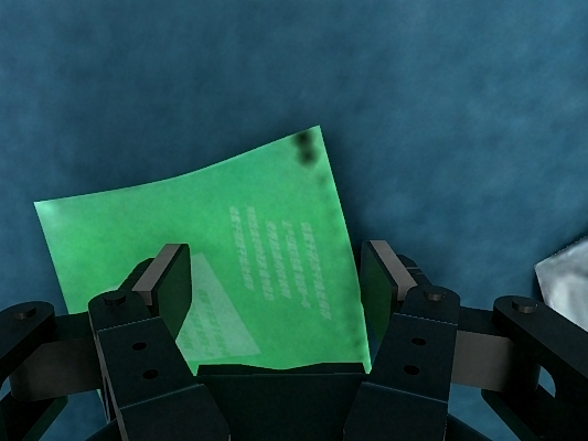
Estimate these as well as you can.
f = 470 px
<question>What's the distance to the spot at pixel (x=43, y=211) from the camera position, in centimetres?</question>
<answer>About 14.9cm</answer>
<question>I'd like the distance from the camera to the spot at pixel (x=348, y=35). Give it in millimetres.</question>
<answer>About 140mm</answer>
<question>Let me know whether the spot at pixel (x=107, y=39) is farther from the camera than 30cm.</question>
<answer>Nope</answer>
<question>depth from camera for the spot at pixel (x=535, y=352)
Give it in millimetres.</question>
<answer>About 96mm</answer>
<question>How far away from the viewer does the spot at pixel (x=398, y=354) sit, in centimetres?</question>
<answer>About 8.1cm</answer>
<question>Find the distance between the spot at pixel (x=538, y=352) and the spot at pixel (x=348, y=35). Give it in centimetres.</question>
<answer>About 9.8cm</answer>
